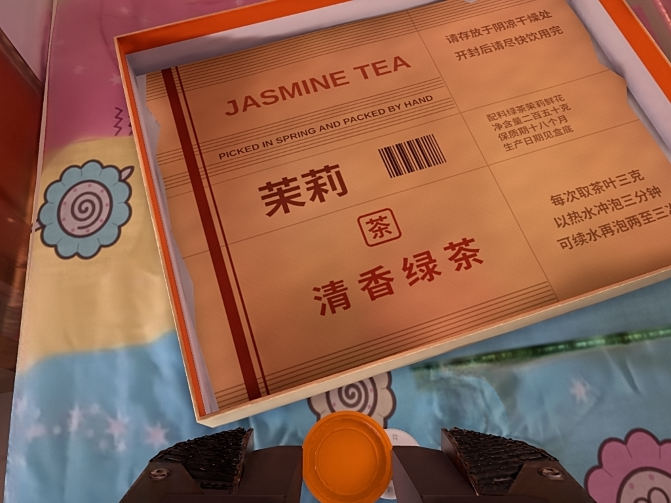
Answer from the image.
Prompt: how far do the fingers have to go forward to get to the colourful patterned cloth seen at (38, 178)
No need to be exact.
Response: 5 in

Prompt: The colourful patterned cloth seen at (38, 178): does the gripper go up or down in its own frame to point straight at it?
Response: up

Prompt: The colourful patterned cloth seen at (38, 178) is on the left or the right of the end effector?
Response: left

